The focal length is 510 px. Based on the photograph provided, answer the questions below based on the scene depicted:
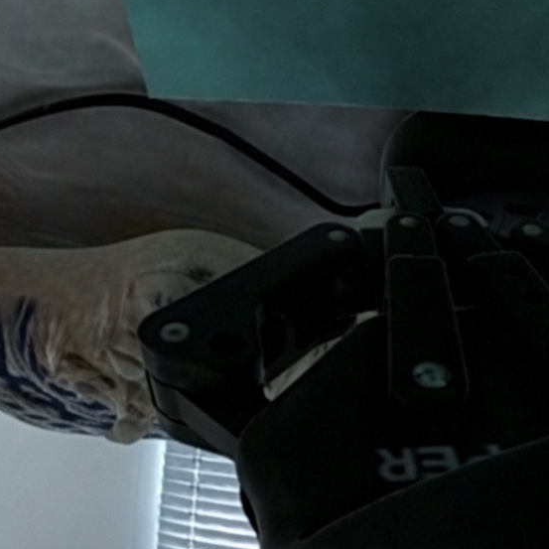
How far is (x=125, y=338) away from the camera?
0.173 m

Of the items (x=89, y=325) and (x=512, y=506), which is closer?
(x=512, y=506)

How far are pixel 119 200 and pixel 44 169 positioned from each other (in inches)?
1.89

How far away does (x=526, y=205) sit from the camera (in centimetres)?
15.0

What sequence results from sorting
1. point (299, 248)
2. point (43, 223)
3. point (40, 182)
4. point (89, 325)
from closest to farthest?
point (299, 248), point (89, 325), point (40, 182), point (43, 223)

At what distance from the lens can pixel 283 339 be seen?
11.2 centimetres

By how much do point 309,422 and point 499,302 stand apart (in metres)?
0.042

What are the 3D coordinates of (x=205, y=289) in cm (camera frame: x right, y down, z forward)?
(-1.4, 0.3, 10.1)

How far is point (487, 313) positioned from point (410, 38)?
0.191 ft

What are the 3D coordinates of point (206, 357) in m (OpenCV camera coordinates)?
(-0.011, 0.014, 0.085)

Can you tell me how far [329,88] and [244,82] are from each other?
0.020 m

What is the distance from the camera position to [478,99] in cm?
11.1

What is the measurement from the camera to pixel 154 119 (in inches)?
7.66

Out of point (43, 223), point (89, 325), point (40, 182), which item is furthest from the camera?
point (43, 223)

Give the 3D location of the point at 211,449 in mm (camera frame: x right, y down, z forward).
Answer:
(-12, 35, 98)

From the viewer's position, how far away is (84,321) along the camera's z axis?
7.79 inches

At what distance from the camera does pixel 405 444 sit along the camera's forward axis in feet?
0.234

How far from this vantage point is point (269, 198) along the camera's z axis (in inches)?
9.01

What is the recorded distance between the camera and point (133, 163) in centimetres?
23.1

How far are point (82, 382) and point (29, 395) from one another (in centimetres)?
9.4

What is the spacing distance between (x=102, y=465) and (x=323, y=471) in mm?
1889

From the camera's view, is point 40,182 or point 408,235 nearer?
point 408,235

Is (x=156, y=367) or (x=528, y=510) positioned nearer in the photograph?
(x=528, y=510)
